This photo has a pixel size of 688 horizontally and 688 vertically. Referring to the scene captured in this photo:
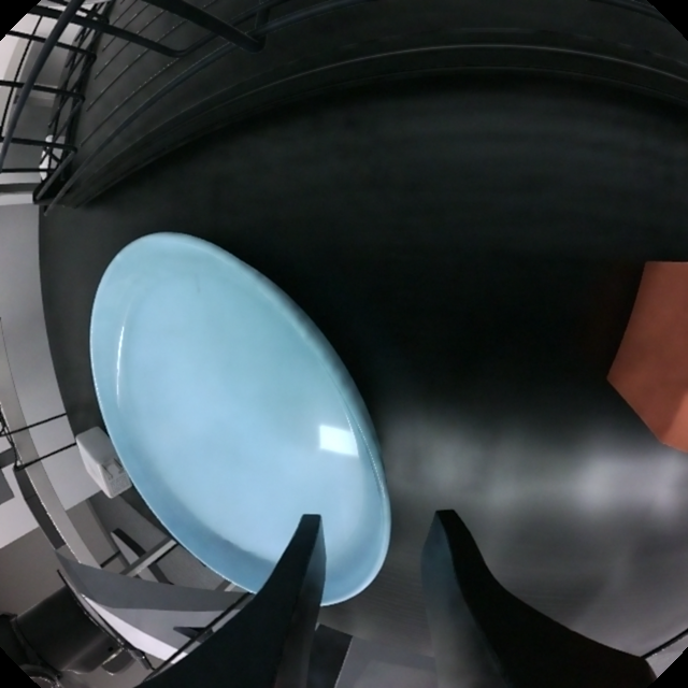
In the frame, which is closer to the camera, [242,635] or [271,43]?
[242,635]

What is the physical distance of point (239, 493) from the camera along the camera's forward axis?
0.136 meters

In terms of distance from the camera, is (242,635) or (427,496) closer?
(242,635)

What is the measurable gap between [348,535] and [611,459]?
0.101m

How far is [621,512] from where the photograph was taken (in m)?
0.068

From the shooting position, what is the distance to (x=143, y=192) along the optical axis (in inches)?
4.91

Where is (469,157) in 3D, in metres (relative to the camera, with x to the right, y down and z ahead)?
(0.033, -0.049, 0.069)

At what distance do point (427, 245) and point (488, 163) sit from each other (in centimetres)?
2.9

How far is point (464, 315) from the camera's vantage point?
8.0 cm

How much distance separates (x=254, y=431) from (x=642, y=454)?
140 millimetres

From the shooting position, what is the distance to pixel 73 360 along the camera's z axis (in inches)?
8.77

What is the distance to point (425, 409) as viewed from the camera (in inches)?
3.59

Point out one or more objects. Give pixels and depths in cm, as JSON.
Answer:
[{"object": "black dish rack", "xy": [190, 49], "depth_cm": 5.5}, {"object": "light blue plate", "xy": [230, 443], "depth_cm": 12.7}]

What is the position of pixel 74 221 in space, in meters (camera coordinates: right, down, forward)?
(-0.213, -0.096, 0.172)

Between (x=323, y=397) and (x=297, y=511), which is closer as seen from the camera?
(x=323, y=397)

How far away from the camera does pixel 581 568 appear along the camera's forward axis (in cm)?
7.7

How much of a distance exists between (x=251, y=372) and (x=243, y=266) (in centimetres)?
4.5

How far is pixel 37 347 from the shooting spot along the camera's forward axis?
0.985 m
